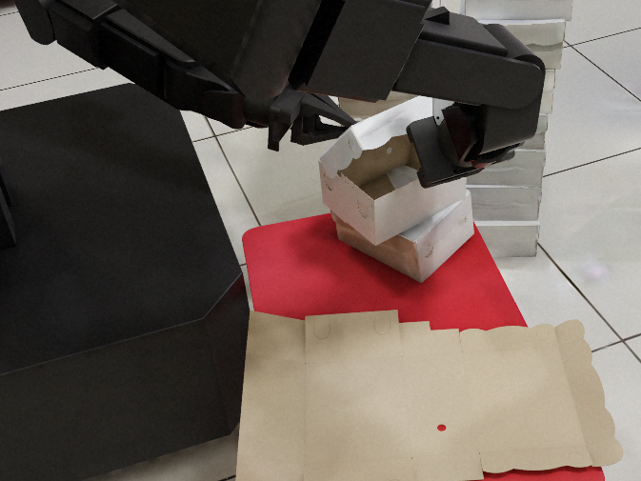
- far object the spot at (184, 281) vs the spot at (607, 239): the spot at (607, 239)
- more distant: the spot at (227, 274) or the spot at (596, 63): the spot at (596, 63)
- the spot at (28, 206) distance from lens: 4 ft
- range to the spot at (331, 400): 3 ft
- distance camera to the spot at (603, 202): 5 ft
